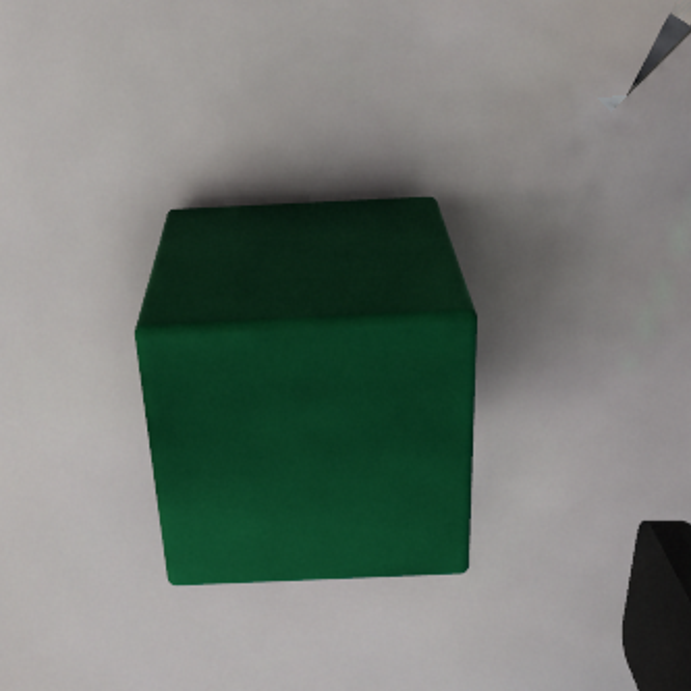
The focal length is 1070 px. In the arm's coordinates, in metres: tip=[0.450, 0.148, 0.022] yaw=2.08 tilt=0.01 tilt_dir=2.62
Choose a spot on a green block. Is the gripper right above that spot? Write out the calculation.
Green block: pixel (312, 399)
Going straight down, the gripper lands at: (301, 469)
Gap right in the picture ≈ 0.001 m
Gap up in the picture ≈ 0.013 m
Picture right, in the arm's axes = (cos(yaw), sin(yaw)) = (cos(2.08), sin(2.08)) = (-0.487, 0.873)
Picture up, in the arm's axes = (-sin(yaw), cos(yaw)) = (-0.873, -0.487)
Move = gap right × picture right + gap up × picture up = 0.001 × (-0.487, 0.873) + 0.013 × (-0.873, -0.487) = (-0.012, -0.005) m
New position = tip + move = (0.450, 0.148) + (-0.012, -0.005) = (0.438, 0.143) m
Distance to move = √((-0.012)² + (-0.005)²) = 0.013 m
Lined up (within 0.02 m)? 0.013 < 0.02, so yes
